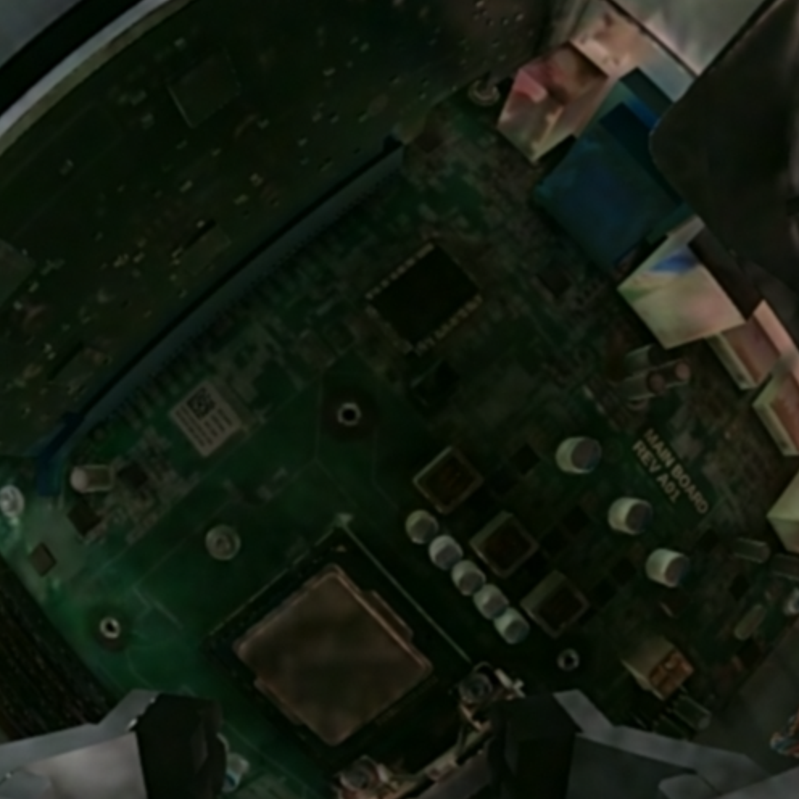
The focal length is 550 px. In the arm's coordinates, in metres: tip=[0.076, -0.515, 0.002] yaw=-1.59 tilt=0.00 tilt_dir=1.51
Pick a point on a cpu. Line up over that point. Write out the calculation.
Cpu: pixel (308, 654)
Where the gripper would land: (357, 685)
Gap right in the picture ~ -0.010 m
Gap up in the picture ~ 0.007 m
Picture right, in the arm's axes = (cos(yaw), sin(yaw)) = (cos(-1.59), sin(-1.59)) = (-0.019, -1.000)
Picture up, in the arm's axes = (-sin(yaw), cos(yaw)) = (1.000, -0.019)
Move = gap right * picture right + gap up * picture up = -0.010 * (-0.019, -1.000) + 0.007 * (1.000, -0.019) = (0.007, 0.010) m
Target = tip + move = (0.076, -0.515) + (0.007, 0.010) = (0.083, -0.505) m
Length of the move = sqrt(0.007**2 + 0.010**2) = 0.012 m
Lined up before moving (within 0.02 m)? 0.012 < 0.02, so yes
